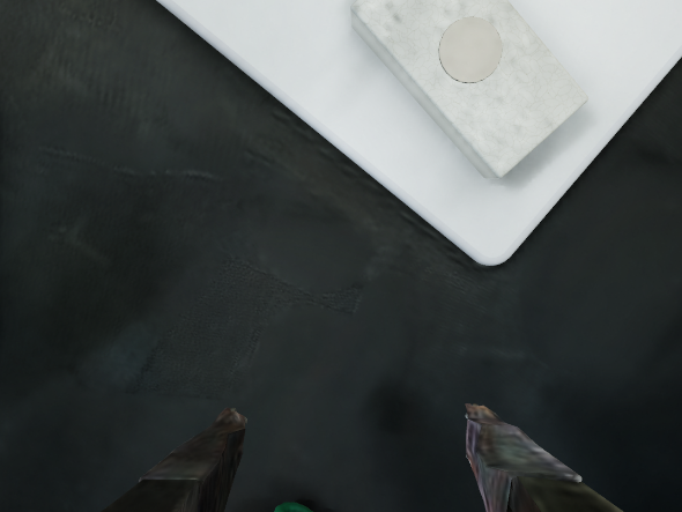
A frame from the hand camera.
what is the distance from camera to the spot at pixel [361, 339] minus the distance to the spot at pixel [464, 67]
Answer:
42 mm
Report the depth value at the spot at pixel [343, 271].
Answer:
203 mm
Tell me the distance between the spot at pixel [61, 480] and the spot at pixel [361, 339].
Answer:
135 mm
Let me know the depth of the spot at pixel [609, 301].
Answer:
201 mm
